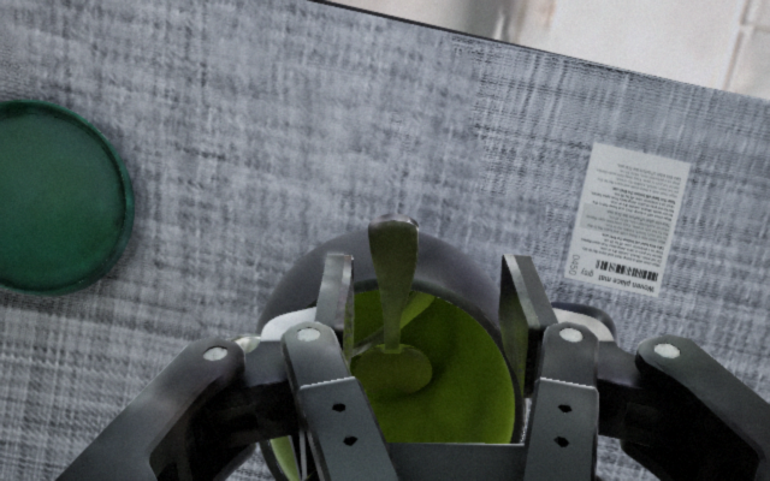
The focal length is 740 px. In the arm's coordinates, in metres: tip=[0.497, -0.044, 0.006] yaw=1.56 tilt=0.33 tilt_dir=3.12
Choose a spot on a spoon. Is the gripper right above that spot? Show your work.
Spoon: at (394, 278)
Spot straight below the gripper: (419, 259)
Gap right in the picture ≈ -0.009 m
Gap up in the picture ≈ -0.001 m
Picture right, in the arm's axes = (cos(yaw), sin(yaw)) = (cos(1.56), sin(1.56)) = (0.011, 1.000)
Picture up, in the arm's axes = (-sin(yaw), cos(yaw)) = (-1.000, 0.011)
Move = gap right × picture right + gap up × picture up = -0.009 × (0.011, 1.000) + (-0.001) × (-1.000, 0.011) = (0.001, -0.009) m
Target = tip + move = (0.497, -0.044) + (0.001, -0.009) = (0.498, -0.053) m
Length of the move = √(0.001² + (-0.009)²) = 0.009 m
Lined up (within 0.02 m)? 0.009 < 0.02, so yes
